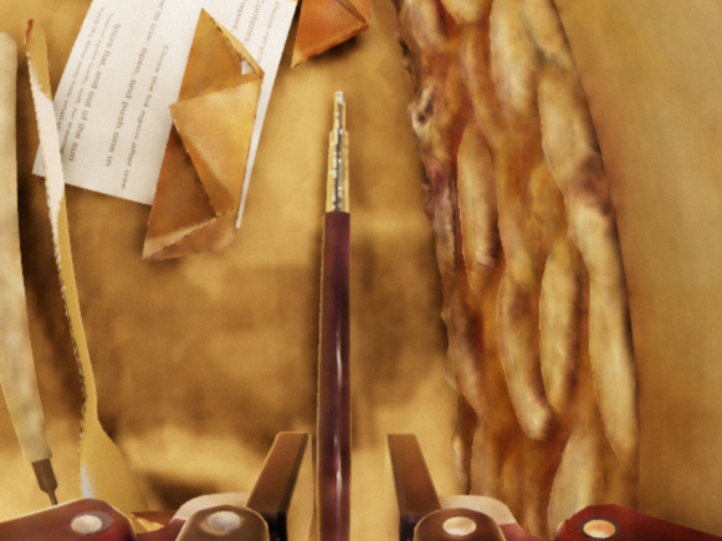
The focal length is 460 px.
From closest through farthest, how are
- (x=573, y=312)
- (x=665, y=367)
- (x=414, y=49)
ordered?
(x=665, y=367), (x=573, y=312), (x=414, y=49)

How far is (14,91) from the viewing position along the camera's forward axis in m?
0.097

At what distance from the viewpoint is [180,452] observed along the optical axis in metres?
0.109

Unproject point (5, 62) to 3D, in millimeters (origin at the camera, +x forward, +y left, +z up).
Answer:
(94, 103, 58)

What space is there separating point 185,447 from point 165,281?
0.044 metres

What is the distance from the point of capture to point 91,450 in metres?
0.088

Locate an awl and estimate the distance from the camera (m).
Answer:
[1,275], 0.081 m

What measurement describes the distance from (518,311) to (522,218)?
21mm

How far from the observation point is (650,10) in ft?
0.176

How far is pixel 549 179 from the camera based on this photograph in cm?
8.7

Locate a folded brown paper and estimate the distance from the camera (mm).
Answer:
[190,210], 108 mm

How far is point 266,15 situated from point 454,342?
107 mm

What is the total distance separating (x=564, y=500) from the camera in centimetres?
8.3

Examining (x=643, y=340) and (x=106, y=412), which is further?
(x=106, y=412)

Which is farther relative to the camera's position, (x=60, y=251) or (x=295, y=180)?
(x=295, y=180)

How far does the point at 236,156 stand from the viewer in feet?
0.355

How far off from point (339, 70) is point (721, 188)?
4.43 inches

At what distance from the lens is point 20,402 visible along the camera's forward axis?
0.076 m

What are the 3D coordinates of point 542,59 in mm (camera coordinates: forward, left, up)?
(84, -39, 44)

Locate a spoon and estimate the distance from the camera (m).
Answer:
(105, 481), 0.092 m
